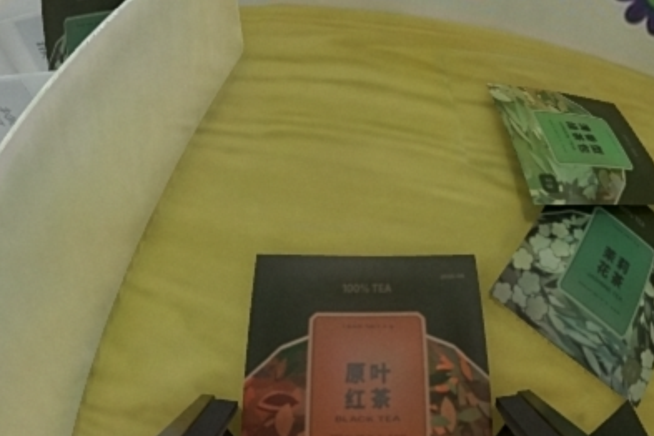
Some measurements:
Prompt: Gripper-to-tea bag at pixel x=566, y=280 alignment offset, please.
A) 0.076 metres left, 0.041 metres down B) 0.076 metres right, 0.041 metres up C) 0.076 metres right, 0.041 metres down D) 0.076 metres left, 0.041 metres up
Response: B

Prompt: how much further forward from the jaw tips to the tea bag at pixel x=566, y=280
Response: 0.014 metres

